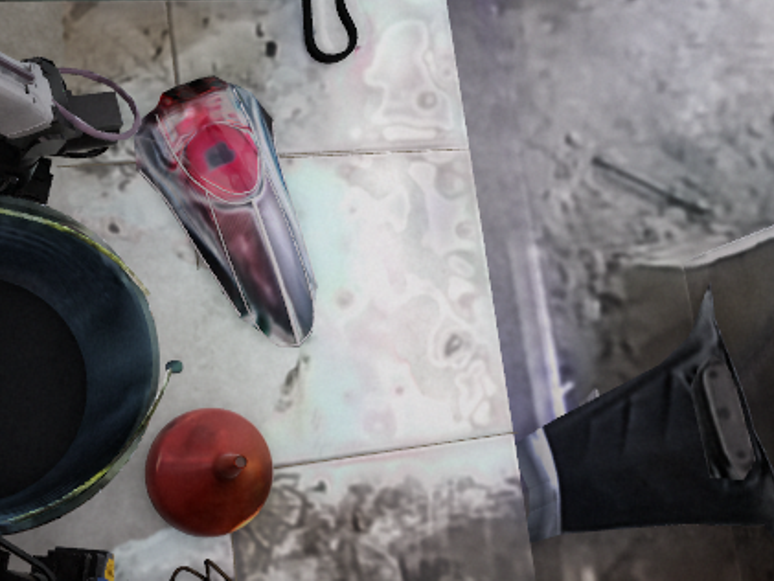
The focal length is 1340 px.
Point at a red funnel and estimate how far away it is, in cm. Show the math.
Pixel: (208, 445)
Edges: (145, 473), (273, 473)
Size in pixels = 273 − 145 = 128 px
True size ≈ 15.2 cm
Depth = focal length × true size / size in pixels = 1340 × 15.2 / 128 = 159.1 cm
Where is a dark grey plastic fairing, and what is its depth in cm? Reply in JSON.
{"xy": [695, 403], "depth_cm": 171.9}
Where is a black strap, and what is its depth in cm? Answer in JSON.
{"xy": [352, 45], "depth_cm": 183.8}
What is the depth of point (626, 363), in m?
2.02
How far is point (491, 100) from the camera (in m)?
2.05
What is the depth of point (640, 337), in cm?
204.0
